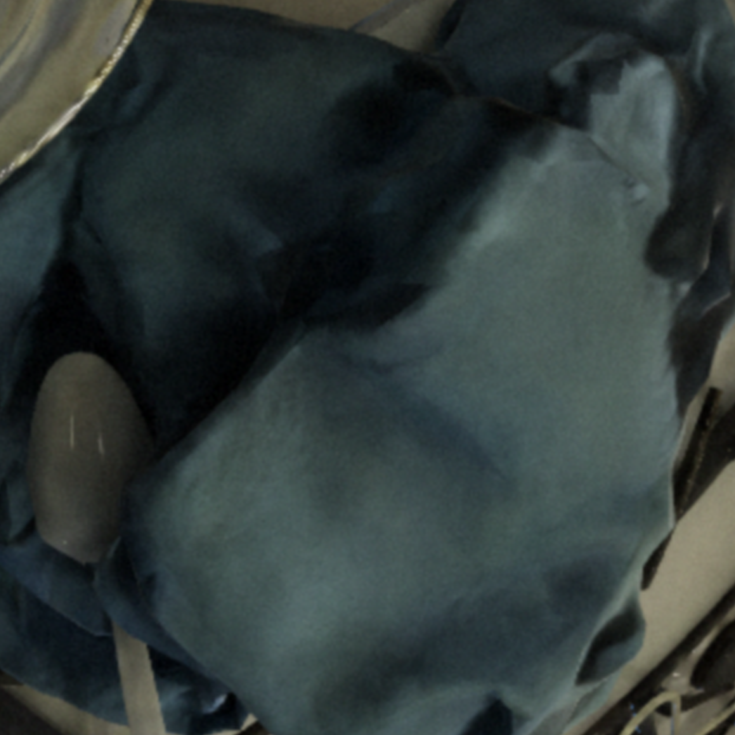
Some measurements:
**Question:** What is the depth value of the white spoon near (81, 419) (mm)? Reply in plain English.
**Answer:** It's about 154 millimetres away.

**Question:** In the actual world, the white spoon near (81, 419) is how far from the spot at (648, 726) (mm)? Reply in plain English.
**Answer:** I'd say 514 millimetres.

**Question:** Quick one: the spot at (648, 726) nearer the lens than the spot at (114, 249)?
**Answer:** No.

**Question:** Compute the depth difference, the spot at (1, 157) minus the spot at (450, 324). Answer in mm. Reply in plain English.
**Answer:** Just about -61 millimetres.

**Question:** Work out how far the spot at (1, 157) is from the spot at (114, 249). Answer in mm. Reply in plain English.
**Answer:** 64 millimetres

